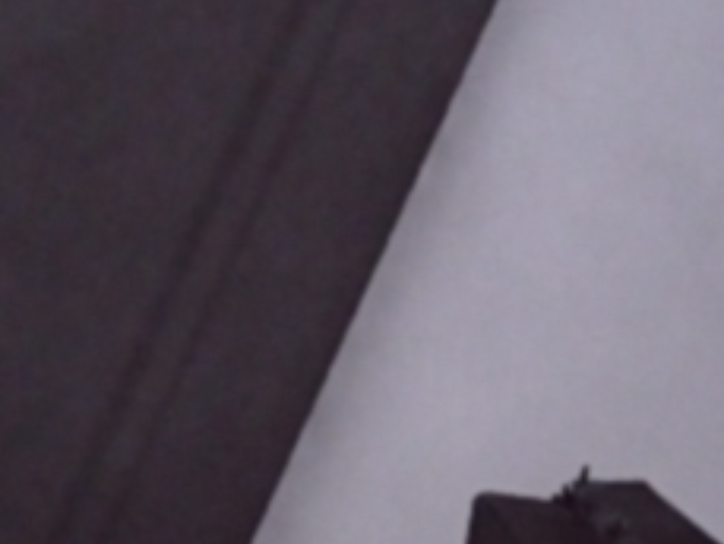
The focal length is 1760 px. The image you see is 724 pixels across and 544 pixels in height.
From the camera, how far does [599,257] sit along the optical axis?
186mm

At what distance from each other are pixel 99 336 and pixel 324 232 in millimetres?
23

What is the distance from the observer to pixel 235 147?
15.7 centimetres

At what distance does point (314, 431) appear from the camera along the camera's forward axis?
0.176 metres

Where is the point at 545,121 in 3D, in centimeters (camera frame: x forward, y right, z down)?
(18.1, 1.8, -1.5)

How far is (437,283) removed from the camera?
179mm

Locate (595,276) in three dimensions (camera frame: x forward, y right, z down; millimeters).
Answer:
(186, 24, 0)

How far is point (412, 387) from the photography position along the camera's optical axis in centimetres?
17.9

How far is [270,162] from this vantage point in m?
0.159

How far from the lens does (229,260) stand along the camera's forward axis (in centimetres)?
15.9

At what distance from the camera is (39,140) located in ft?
0.489

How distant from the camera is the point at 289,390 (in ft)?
0.536

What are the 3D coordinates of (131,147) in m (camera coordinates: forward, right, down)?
(0.153, -0.020, -0.011)
